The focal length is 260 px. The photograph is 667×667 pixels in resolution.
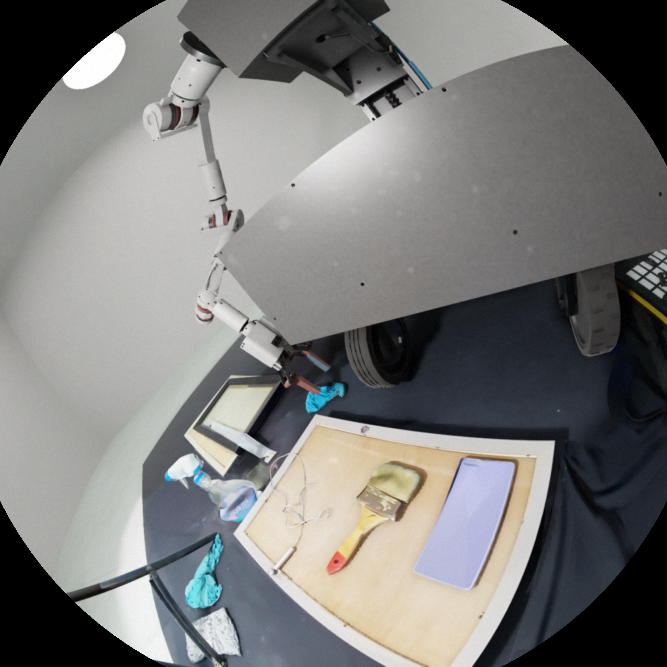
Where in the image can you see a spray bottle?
(236, 497)

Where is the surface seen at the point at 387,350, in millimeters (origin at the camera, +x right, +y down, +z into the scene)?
(95, 31, 444)

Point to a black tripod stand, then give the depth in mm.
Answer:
[206, 539], 369 mm

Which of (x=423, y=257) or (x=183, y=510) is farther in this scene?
(x=183, y=510)

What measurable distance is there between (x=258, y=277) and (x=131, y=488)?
1.397m

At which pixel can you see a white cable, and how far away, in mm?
(280,564), 259 mm

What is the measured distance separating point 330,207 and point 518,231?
17.8 cm

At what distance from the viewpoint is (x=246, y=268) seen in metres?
0.343

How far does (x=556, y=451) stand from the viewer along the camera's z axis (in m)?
0.211

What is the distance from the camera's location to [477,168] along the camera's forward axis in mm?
152

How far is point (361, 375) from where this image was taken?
1.399ft

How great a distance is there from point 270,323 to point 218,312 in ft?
0.392

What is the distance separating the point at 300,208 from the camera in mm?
246

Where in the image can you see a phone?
[460,552]

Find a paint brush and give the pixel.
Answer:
[386, 493]

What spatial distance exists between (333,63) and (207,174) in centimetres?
44.8

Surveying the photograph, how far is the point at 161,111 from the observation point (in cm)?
32.9

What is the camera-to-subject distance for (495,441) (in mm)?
253

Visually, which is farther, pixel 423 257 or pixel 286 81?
pixel 286 81

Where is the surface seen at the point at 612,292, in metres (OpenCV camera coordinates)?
(0.311, -0.046, 0.161)

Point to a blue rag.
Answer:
[311, 399]

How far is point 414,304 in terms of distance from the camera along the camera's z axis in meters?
0.272

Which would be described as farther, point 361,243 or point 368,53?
point 368,53
